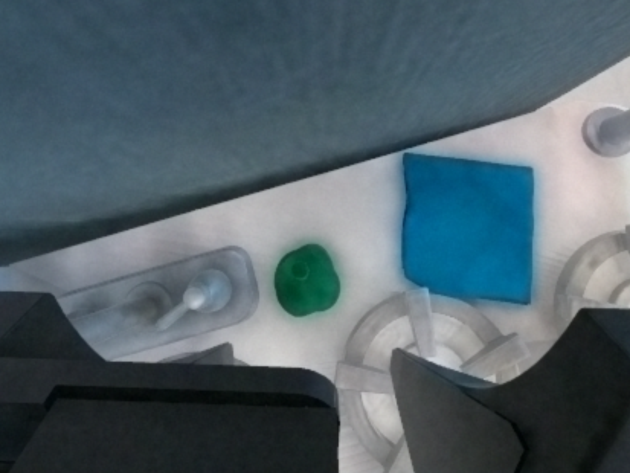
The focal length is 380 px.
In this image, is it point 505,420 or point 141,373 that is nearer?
point 141,373

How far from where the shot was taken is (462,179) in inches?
11.69

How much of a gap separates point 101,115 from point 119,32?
0.054 m

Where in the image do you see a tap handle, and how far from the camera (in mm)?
(205, 299), 250 mm

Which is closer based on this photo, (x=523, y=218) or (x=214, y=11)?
(x=214, y=11)

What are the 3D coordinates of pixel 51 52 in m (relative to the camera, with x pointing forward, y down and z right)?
(0.089, -0.048, -0.068)

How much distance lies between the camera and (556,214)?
30.5 centimetres

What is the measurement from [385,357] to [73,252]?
0.858 ft

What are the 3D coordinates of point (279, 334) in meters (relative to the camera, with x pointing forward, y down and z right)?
(0.308, 0.071, -0.028)

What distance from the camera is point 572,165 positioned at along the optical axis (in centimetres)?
30.4

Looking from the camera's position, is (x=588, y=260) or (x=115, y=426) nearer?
(x=115, y=426)

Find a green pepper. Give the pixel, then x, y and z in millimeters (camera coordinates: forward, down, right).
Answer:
(304, 270), at (269, 19, -8)

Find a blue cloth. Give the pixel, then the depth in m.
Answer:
(452,197), 0.298 m

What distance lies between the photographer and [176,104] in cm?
13.8

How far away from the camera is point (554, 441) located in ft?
0.206

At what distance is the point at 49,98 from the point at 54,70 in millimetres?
18

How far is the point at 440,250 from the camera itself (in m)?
0.297

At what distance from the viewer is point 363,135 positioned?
26.6 centimetres

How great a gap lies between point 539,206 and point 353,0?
269 millimetres

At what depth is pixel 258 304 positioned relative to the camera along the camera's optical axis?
30.9 cm
